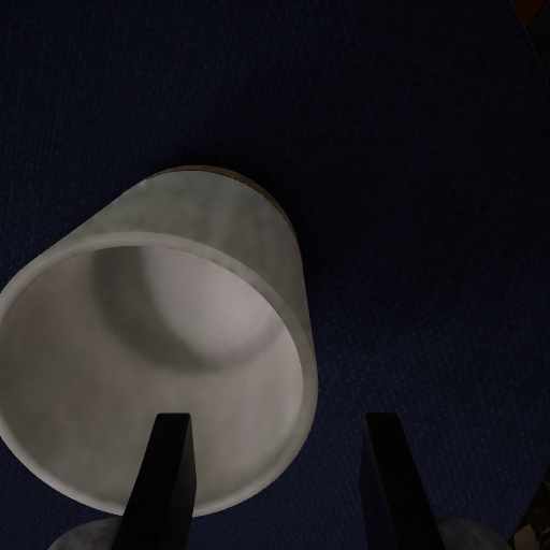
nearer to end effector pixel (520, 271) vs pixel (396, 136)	pixel (396, 136)
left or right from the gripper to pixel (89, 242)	left
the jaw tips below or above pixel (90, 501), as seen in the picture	above
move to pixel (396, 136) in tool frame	right 2.0 in, up 2.0 in and forward 5.2 in
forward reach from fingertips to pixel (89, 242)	0.7 in
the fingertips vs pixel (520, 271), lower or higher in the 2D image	lower
